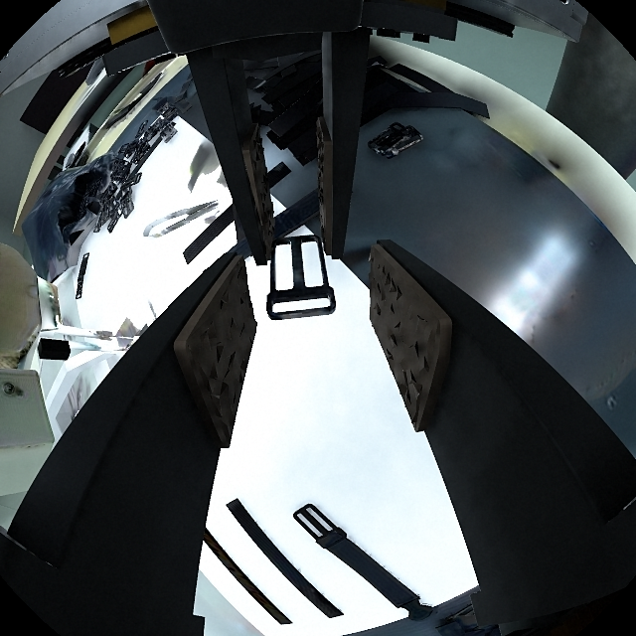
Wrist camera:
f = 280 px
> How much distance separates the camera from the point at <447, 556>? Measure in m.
0.131 metres
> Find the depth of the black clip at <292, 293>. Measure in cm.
9.0 centimetres
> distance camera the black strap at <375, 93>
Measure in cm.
18.4 centimetres
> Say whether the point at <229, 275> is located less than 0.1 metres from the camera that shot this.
yes
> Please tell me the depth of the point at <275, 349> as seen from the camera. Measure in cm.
19.4 centimetres
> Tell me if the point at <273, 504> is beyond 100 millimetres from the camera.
yes
